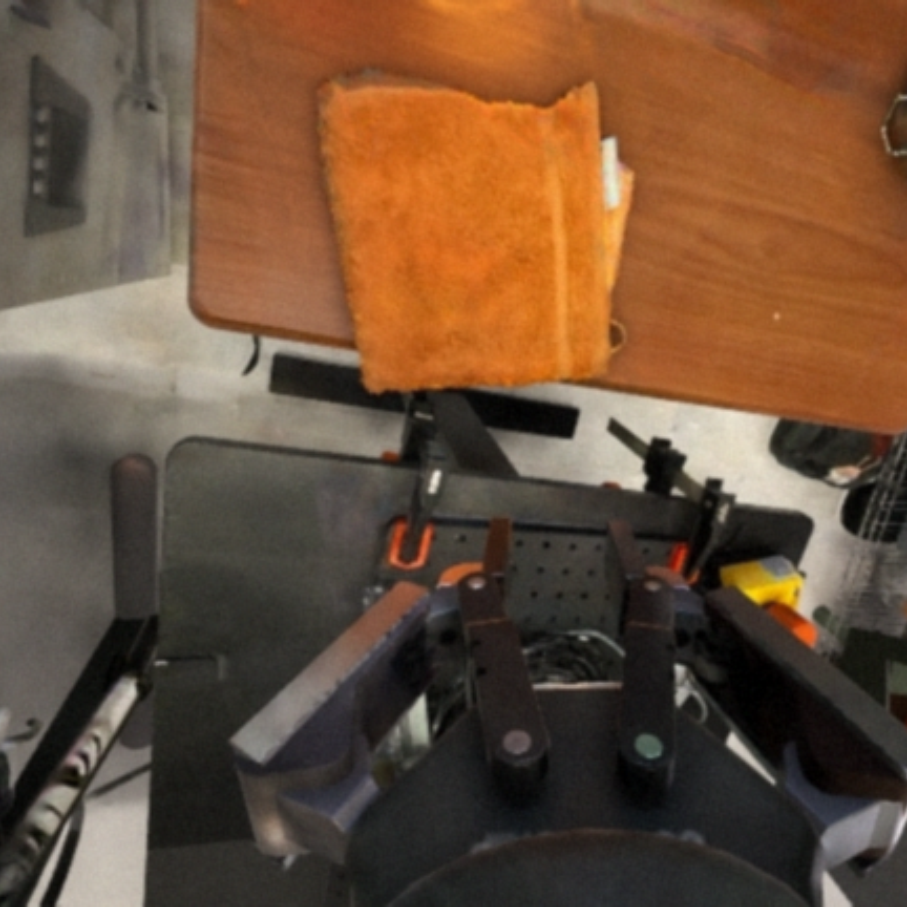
would 600 millimeters of forward travel leave the gripper short of the metal bowl at pixel (905, 162)
(Y/N) N
find the forward offset of the orange folded towel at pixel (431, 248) from the fingertips along the gripper's pointing direction Roughly 203 millimeters ahead of the tips.
Camera view: the orange folded towel left or right of the gripper? That's left.
How far away from the fingertips is the spot at pixel (763, 51)? It measures 378 millimeters.
Is the metal bowl at pixel (905, 162) on the left or right of the gripper as seen in the photo? Pretty sure it's right.
Looking through the gripper camera, what's the vertical distance between the gripper's aim line and the orange folded towel? It's 90 millimeters up.
